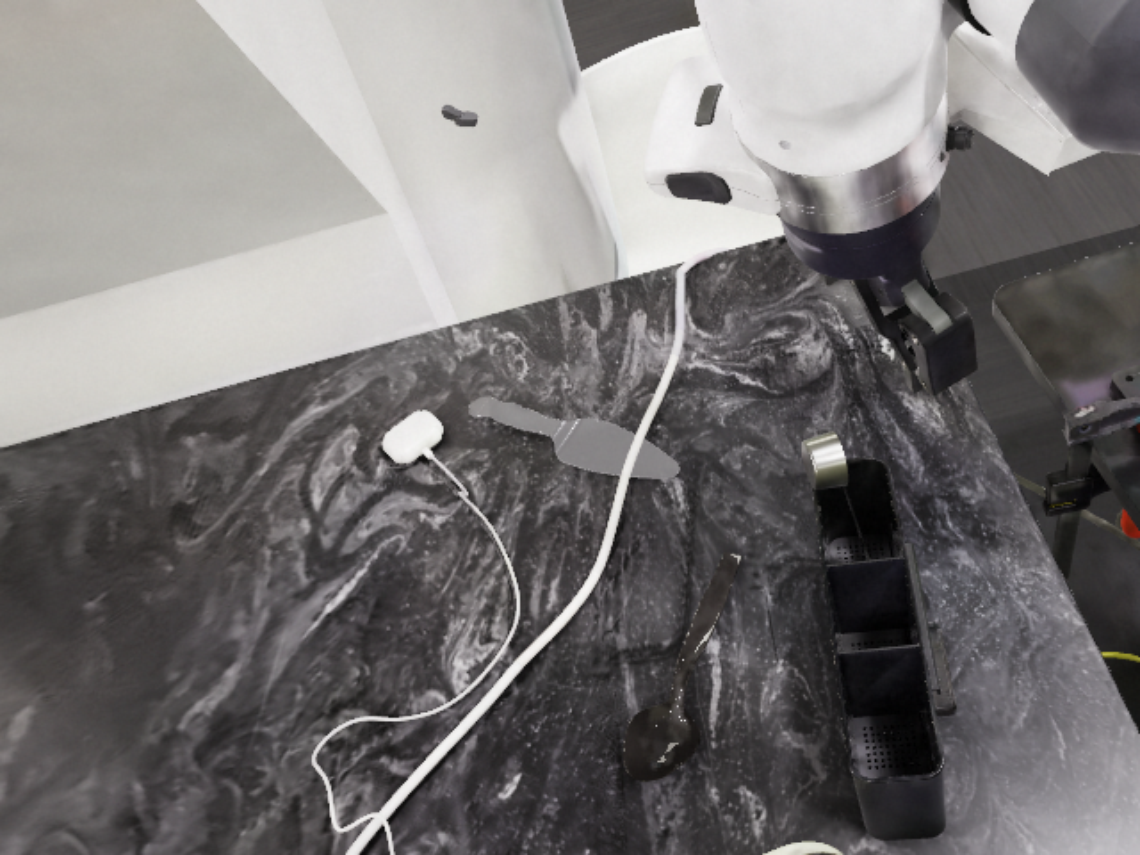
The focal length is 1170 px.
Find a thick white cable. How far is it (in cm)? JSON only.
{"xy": [410, 788], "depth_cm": 93.3}
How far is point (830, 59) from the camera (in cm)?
40.1
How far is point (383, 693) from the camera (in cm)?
100.3
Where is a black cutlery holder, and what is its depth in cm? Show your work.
Pixel: (898, 675)
Edges: (864, 456), (916, 838)
Apparent span = sqrt((916 - 864)^2 + (838 - 456)^2) = 386 px
Real span: about 28.2 cm
Distance = focal length * real span / apparent span = 1170 * 28.2 / 386 = 85.5 cm
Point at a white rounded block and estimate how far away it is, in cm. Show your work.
Pixel: (410, 437)
Edges: (393, 459), (436, 417)
Apparent span = sqrt((436 - 393)^2 + (459 - 417)^2) = 60 px
Real span: about 6.0 cm
Distance = focal length * real span / apparent span = 1170 * 6.0 / 60 = 117.0 cm
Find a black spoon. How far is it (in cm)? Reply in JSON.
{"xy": [643, 752], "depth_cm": 90.1}
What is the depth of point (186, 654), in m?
1.079
